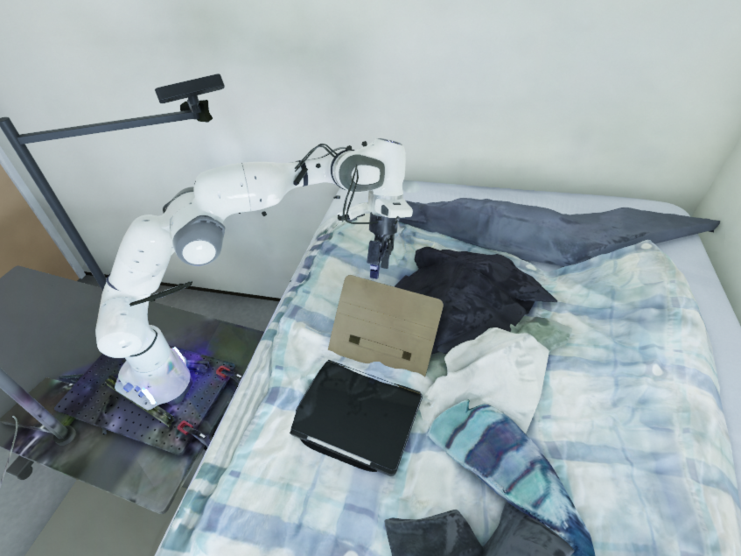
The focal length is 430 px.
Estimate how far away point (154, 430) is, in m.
1.265
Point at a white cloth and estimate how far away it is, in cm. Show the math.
Position in the image: (475, 369)
Opposite edges: (447, 373), (541, 391)
Apparent span = sqrt((541 - 447)^2 + (391 - 373)^2) = 96 px
True span ≈ 22.6 cm
Distance from the camera = focal length * true span / apparent span = 430 * 22.6 / 96 = 101.2 cm
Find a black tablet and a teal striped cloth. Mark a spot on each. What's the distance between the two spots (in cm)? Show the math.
Black tablet: at (358, 412), depth ≈ 108.8 cm
Teal striped cloth: at (534, 491), depth ≈ 85.3 cm
Gap across the image ≈ 35.6 cm
Depth gap = 108.8 - 85.3 = 23.5 cm
Distance = sqrt(gap across the image^2 + depth gap^2) = sqrt(35.6^2 + 23.5^2) = 42.7 cm
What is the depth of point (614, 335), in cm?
117.6
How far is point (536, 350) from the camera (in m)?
1.100
